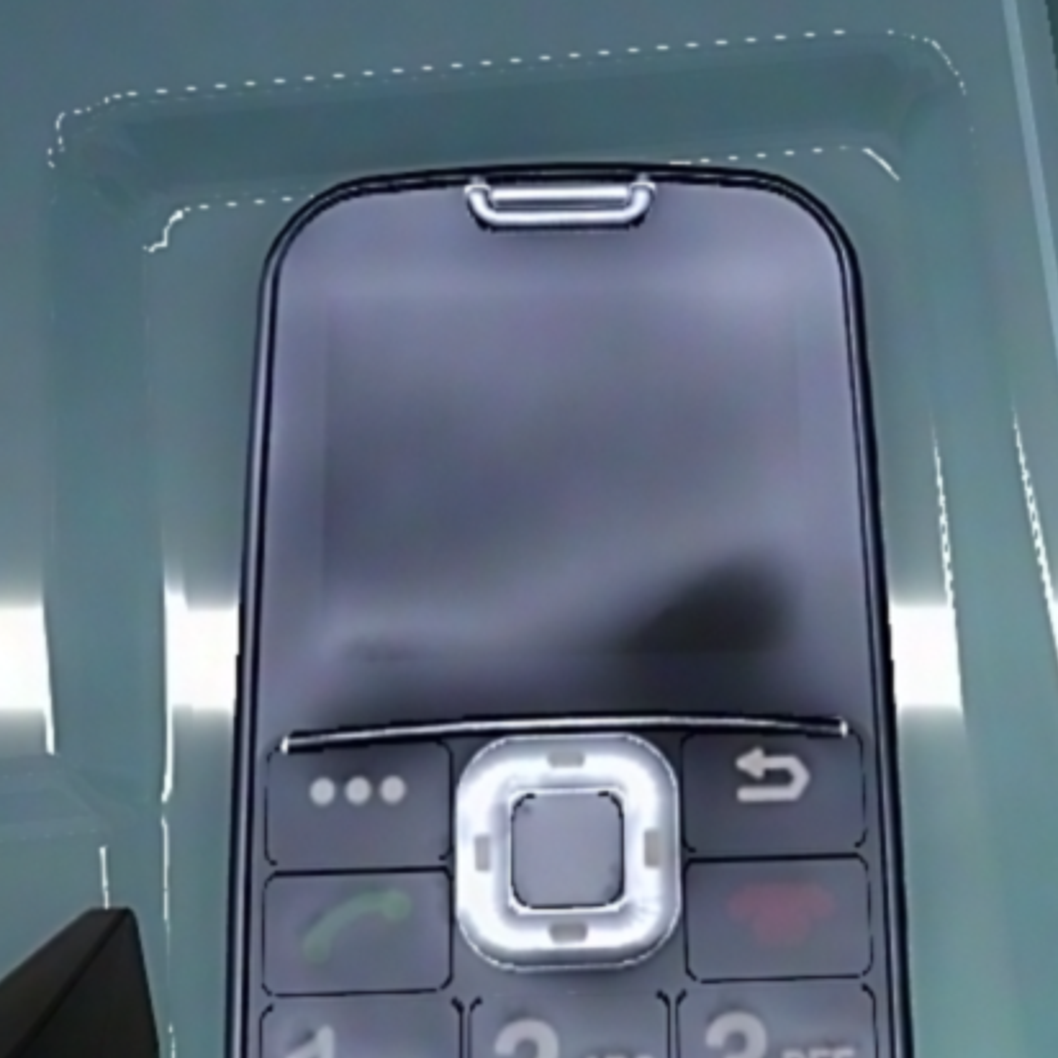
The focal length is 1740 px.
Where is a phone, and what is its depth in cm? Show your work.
Position in the image: (692, 1018)
Edge pixels: (234, 739), (898, 739)
Size in pixels = 898 − 234 = 664 px
Physical size ≈ 5.3 cm
Depth = focal length × physical size / size in pixels = 1740 × 5.3 / 664 = 13.9 cm
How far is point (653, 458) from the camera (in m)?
0.14
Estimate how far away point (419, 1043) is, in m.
0.13
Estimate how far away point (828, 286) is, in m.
0.15
